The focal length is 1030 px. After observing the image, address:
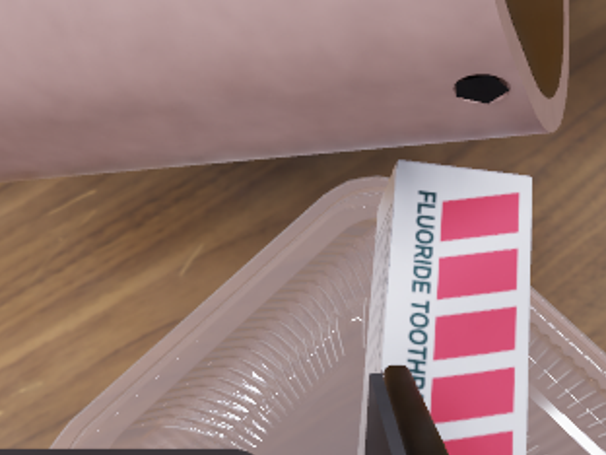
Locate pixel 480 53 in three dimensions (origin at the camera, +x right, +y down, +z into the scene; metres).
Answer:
(0.016, -0.016, 0.096)

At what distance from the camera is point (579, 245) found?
1.212 ft

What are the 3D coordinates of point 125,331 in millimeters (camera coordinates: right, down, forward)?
(-60, 35, 342)

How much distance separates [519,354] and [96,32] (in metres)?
0.159

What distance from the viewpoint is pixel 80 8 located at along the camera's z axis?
103 mm

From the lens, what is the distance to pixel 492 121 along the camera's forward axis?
0.108 metres

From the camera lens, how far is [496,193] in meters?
0.254

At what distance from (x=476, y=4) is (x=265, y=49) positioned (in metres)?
0.021

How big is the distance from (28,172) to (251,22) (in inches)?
1.86

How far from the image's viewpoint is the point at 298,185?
36.8 cm

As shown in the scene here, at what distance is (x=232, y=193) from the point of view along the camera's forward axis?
365mm

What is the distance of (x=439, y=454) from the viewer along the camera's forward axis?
14.2 cm

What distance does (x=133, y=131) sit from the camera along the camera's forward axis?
4.62 inches

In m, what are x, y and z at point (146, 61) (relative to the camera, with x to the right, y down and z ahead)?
(-0.016, -0.017, 0.105)

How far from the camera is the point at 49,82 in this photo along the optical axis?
0.111 m

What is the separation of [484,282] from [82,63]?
155 millimetres
